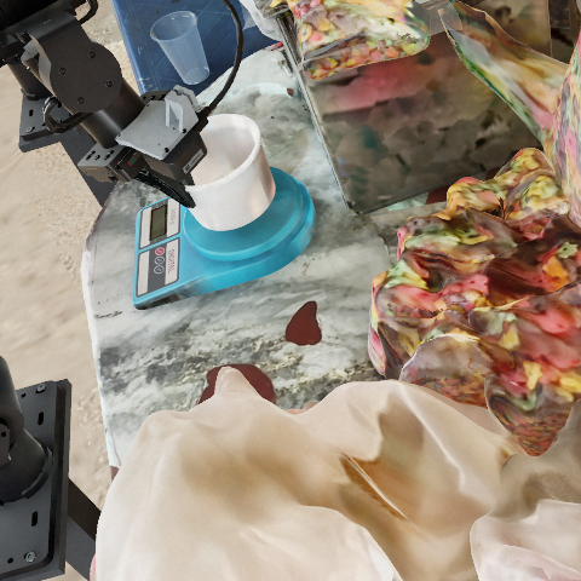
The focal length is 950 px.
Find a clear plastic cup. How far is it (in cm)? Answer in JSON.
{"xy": [187, 50], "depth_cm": 138.8}
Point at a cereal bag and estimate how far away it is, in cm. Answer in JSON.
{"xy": [432, 293], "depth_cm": 81.2}
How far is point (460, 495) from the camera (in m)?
0.619
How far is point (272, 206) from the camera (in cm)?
100.5
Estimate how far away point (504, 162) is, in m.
1.025
